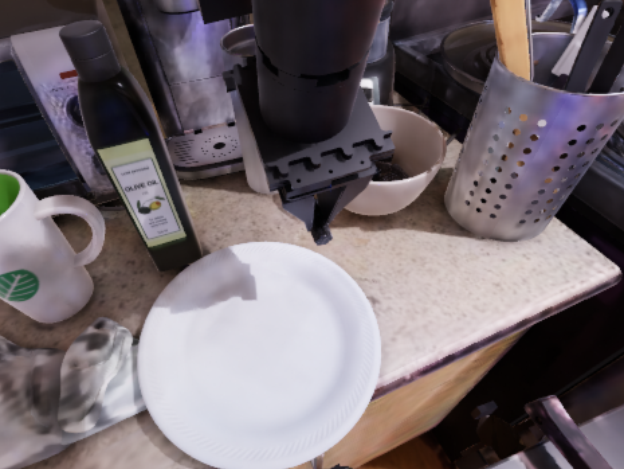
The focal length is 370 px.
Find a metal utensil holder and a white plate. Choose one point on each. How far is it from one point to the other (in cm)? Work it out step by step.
Metal utensil holder: pixel (501, 89), depth ≈ 32.5 cm
White plate: pixel (254, 348), depth ≈ 34.7 cm
Difference across the image ≈ 32.3 cm
Depth difference = 34.7 − 32.5 = 2.2 cm
Straight-line distance = √(difference across the image² + depth difference²) = √(32.3² + 2.2²) = 32.4 cm
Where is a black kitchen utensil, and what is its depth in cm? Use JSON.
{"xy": [592, 34], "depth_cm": 29.6}
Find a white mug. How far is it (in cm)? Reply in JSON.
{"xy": [10, 247], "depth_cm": 29.9}
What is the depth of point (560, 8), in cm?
70.4
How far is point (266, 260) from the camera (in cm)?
40.5
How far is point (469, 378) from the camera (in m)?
0.655
